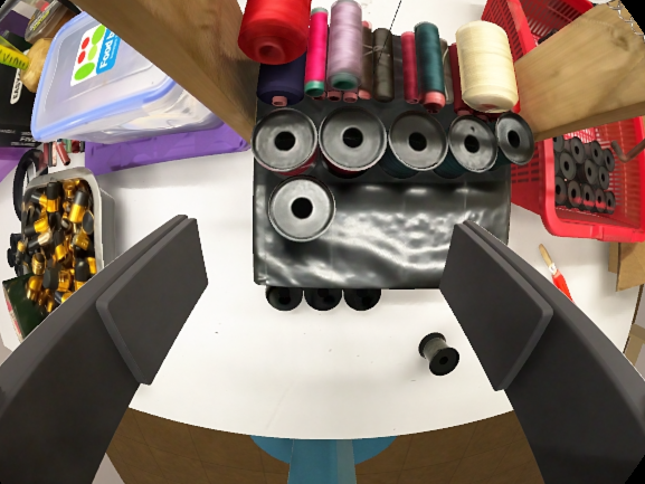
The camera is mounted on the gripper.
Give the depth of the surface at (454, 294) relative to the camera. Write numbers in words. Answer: Sixty-nine millimetres.
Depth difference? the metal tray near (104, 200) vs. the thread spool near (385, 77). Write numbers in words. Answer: Sixty-eight millimetres.
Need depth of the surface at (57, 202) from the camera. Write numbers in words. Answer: One hundred eighty-one millimetres.
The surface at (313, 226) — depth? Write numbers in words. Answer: One hundred twenty-five millimetres.
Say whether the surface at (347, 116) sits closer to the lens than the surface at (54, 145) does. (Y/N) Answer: Y.
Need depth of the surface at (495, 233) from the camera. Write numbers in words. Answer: One hundred fifty-six millimetres.
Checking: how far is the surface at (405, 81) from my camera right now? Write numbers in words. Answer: One hundred thirty-nine millimetres.
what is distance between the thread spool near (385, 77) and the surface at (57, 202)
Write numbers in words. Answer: Three hundred seventeen millimetres.
